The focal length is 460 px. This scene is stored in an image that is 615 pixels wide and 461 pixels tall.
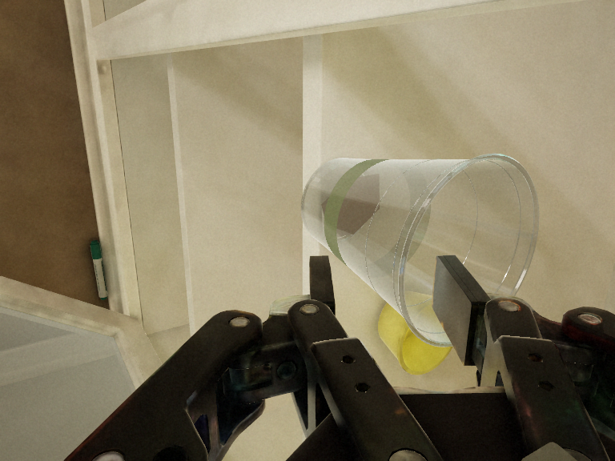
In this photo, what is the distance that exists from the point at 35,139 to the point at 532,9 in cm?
77.9

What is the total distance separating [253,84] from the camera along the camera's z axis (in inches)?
21.19

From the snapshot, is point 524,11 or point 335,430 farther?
point 524,11

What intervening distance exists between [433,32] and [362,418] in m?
0.276

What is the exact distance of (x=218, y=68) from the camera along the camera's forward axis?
51.2 centimetres

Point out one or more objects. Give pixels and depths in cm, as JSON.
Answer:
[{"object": "marker", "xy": [98, 262], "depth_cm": 88.8}]

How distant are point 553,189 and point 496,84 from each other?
13.4 centimetres

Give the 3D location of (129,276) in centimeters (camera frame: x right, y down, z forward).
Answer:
(-32.6, 8.4, 84.6)

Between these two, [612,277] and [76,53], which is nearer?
[612,277]

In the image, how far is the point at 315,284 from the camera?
143mm

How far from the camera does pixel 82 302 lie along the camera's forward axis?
0.805 metres

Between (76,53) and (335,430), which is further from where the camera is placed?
(76,53)

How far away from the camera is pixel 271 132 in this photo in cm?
56.8

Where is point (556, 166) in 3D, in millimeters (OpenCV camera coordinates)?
(221, -57, 410)

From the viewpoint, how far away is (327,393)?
0.089 m

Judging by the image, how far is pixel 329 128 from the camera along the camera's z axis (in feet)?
0.895

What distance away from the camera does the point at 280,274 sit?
2.080 ft

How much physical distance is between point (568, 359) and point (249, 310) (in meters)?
0.531
